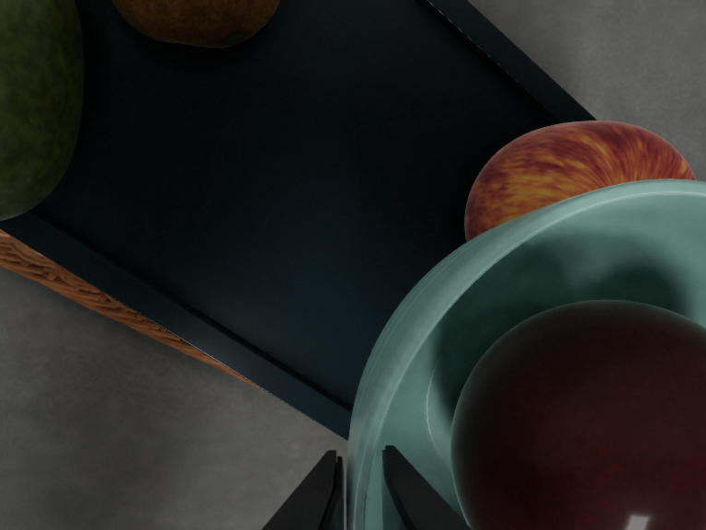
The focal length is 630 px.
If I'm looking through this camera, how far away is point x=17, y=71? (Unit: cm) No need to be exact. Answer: 16 cm
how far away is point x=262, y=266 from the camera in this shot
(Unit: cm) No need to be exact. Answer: 24 cm
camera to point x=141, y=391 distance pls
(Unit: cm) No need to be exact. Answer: 30 cm
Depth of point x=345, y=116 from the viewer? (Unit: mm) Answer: 236 mm
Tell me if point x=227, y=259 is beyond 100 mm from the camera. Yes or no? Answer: Yes
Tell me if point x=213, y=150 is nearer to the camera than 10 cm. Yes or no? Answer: No
